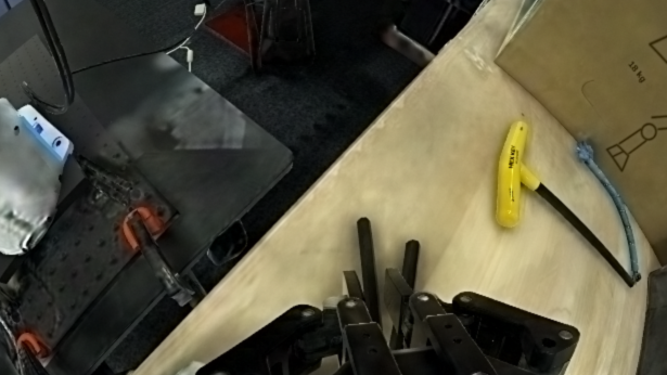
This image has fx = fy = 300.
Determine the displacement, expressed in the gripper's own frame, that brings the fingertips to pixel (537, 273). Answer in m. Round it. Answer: Move the gripper 0.17m right, 0.03m down and 0.04m forward.
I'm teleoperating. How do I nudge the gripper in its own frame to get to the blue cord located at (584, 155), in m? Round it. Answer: Go 0.33m right, 0.08m up and 0.13m forward.
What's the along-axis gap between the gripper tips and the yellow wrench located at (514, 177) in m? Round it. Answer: I'd say 0.06m.
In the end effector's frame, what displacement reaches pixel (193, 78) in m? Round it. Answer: Head 0.21m left, 0.19m up and 0.25m forward.
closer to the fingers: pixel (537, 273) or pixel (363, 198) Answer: It would be pixel (363, 198).
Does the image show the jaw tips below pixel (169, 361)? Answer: No.
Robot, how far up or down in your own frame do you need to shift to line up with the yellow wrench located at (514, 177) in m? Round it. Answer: I'd say 0.06m up.
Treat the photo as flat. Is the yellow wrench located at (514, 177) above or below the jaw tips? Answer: In the photo, the yellow wrench located at (514, 177) is above the jaw tips.
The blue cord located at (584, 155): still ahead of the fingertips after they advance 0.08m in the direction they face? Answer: yes
